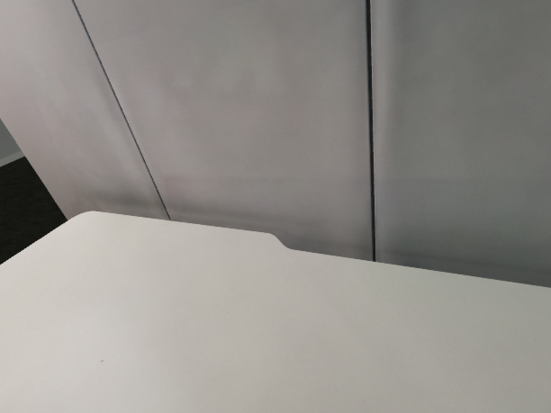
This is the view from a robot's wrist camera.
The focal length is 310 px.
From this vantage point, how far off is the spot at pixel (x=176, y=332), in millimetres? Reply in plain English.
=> The z-distance from the camera to the spot at pixel (x=176, y=332) is 351mm.
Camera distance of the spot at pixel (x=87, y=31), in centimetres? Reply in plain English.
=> The spot at pixel (x=87, y=31) sits 45.0cm from the camera.
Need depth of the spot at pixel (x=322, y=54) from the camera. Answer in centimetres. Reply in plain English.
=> The distance from the camera to the spot at pixel (x=322, y=54) is 34.1cm.
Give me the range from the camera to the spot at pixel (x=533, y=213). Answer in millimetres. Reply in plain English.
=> The camera is separated from the spot at pixel (x=533, y=213) by 345mm.
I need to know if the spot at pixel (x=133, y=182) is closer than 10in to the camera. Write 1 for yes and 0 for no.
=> 0
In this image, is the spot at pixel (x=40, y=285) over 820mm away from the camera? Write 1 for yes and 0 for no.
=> 0
